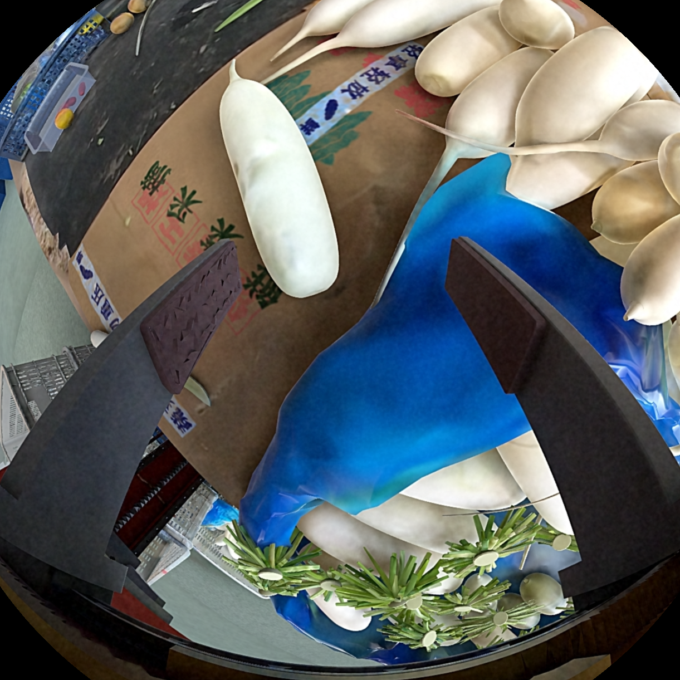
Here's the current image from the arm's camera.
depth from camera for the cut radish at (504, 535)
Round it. 17 cm
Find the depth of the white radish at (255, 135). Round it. 17 cm
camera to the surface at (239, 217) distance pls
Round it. 24 cm
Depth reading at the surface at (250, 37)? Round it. 21 cm
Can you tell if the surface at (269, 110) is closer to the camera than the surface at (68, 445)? no
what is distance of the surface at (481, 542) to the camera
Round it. 17 cm
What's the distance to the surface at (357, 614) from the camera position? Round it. 23 cm
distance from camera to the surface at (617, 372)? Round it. 13 cm
